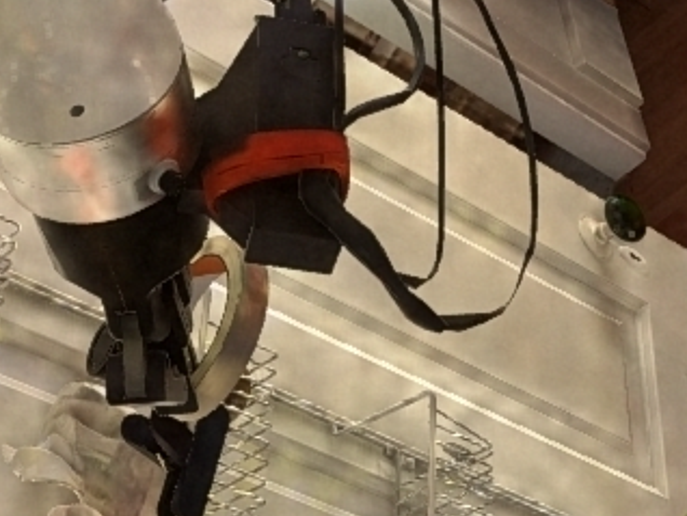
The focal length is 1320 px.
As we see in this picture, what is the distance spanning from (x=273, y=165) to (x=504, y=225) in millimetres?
799

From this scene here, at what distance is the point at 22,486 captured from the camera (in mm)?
841

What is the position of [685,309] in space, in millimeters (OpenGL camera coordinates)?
(369, -56, -1443)

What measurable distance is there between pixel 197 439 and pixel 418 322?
0.289 metres

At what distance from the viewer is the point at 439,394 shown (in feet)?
3.706

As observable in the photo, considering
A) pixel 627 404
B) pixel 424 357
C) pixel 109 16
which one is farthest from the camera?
pixel 627 404

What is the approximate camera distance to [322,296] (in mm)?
1098

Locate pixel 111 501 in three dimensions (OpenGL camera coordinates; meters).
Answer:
(-0.145, -0.153, -0.820)

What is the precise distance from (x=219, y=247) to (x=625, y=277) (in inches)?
30.27

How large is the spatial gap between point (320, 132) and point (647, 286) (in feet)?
3.080

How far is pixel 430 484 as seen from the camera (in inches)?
35.39

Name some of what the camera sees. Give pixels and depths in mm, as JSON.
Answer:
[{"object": "black clip", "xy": [191, 493], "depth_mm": 762}]

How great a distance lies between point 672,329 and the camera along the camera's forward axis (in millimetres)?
1409

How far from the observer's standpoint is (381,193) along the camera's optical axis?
121.3 centimetres

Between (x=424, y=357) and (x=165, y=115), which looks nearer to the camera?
(x=165, y=115)

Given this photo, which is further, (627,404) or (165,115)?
(627,404)

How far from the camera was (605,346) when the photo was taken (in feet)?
4.342

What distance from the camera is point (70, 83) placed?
1.553ft
